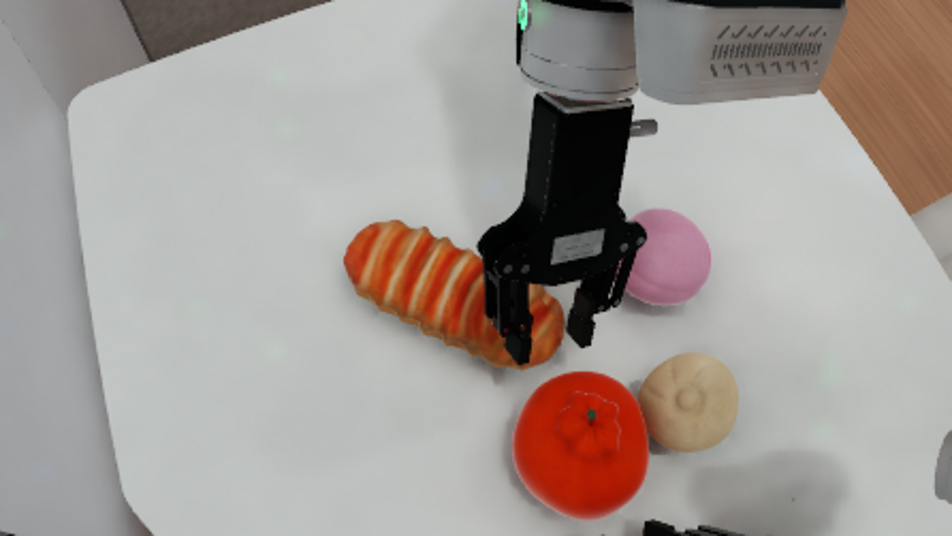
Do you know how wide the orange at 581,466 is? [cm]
7.5
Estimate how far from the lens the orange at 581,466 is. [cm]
40.3
